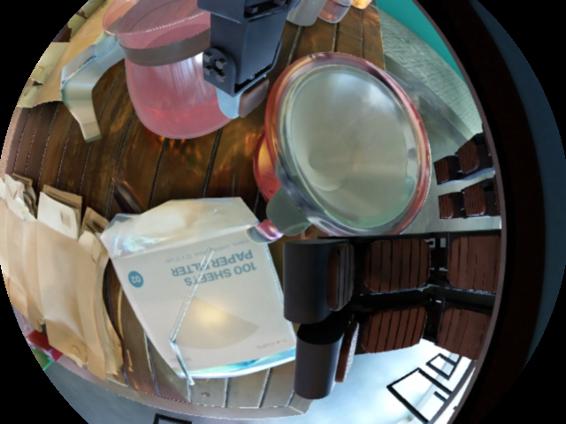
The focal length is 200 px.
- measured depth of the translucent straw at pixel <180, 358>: 13.0 centimeters.
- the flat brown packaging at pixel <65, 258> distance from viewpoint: 12.0 centimeters.
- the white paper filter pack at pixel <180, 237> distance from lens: 13.7 centimeters.
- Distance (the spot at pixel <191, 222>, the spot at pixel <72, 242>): 15.9 centimeters.
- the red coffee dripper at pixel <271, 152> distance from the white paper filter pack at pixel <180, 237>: 10.1 centimeters.
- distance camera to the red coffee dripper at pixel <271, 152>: 8.4 centimeters.
